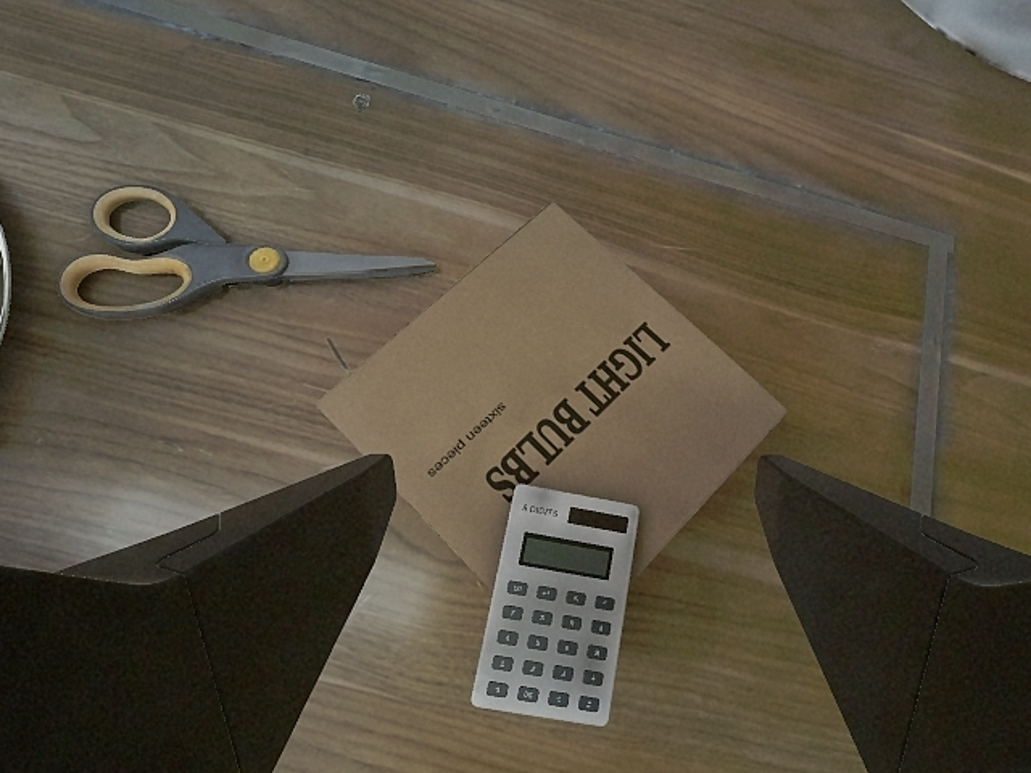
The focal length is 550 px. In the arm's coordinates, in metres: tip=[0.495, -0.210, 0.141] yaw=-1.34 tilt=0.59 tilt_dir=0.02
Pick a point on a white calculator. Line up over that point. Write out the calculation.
White calculator: pixel (567, 644)
Spot straight below the gripper: (540, 502)
Error right in the image ≈ 0.012 m
Error up in the image ≈ -0.056 m
Image right, in the arm's axes = (cos(yaw), sin(yaw)) = (cos(-1.34), sin(-1.34)) = (0.229, -0.973)
Image up, in the arm's axes = (-sin(yaw), cos(yaw)) = (0.973, 0.229)
Move = error right × image right + error up × image up = 0.012 × (0.229, -0.973) + (-0.056) × (0.973, 0.229) = (-0.052, -0.025) m
New position = tip + move = (0.495, -0.210) + (-0.052, -0.025) = (0.443, -0.235) m
Distance to move = √((-0.052)² + (-0.025)²) = 0.058 m
Lined up already (within 0.02 m)? 0.058 ≥ 0.02, so no
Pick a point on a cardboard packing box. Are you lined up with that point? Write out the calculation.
Cardboard packing box: pixel (616, 371)
Spot straight below the gripper: (540, 502)
Error right in the image ≈ 0.035 m
Error up in the image ≈ 0.060 m
Image right, in the arm's axes = (cos(yaw), sin(yaw)) = (cos(-1.34), sin(-1.34)) = (0.229, -0.973)
Image up, in the arm's axes = (-sin(yaw), cos(yaw)) = (0.973, 0.229)
Move = error right × image right + error up × image up = 0.035 × (0.229, -0.973) + 0.060 × (0.973, 0.229) = (0.066, -0.020) m
New position = tip + move = (0.495, -0.210) + (0.066, -0.020) = (0.561, -0.230) m
Distance to move = √(0.066² + (-0.020)²) = 0.069 m
Lined up (within 0.02 m)? 0.069 ≥ 0.02, so no
